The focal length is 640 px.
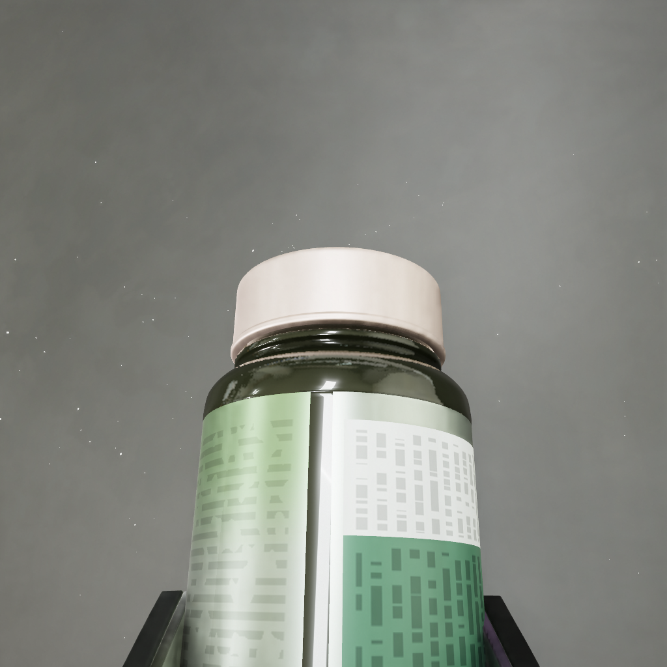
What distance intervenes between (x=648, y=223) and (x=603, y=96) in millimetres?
60

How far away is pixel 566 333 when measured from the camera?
0.25 meters

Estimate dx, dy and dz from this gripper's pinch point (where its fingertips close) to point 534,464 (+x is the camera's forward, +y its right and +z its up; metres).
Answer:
(0.098, 0.077, 0.017)

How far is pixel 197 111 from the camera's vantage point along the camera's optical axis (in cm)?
30.5

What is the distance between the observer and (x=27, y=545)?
270 mm

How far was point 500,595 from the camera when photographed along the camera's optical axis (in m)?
0.24

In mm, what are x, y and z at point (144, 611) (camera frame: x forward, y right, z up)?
(256, -75, -111)

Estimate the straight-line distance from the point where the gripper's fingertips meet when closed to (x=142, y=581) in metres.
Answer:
0.14

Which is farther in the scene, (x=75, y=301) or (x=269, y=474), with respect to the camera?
(x=75, y=301)

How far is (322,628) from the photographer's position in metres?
0.11

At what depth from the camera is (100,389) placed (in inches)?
11.05

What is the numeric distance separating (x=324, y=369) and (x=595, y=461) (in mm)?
157

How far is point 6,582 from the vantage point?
0.27m

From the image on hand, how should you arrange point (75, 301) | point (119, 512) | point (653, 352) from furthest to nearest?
point (75, 301)
point (119, 512)
point (653, 352)

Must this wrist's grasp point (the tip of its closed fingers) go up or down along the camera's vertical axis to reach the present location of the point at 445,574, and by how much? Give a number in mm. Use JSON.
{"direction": "up", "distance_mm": 22}

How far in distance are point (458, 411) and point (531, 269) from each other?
0.14m

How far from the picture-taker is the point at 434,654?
0.11 m

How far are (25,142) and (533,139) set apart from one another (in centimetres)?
24.2

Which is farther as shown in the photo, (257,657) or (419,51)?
(419,51)

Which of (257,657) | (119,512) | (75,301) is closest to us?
(257,657)

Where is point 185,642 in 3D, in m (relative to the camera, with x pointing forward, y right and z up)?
(0.125, -0.029, -0.060)

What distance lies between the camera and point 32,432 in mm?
281

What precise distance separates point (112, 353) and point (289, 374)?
17.9cm

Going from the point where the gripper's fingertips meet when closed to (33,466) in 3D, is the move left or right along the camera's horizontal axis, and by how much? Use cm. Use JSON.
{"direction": "left", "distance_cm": 13.0}

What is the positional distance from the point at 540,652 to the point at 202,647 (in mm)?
159

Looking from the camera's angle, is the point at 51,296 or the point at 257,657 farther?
the point at 51,296

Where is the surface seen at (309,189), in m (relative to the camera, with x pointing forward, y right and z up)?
(0.286, -0.011, 0.064)
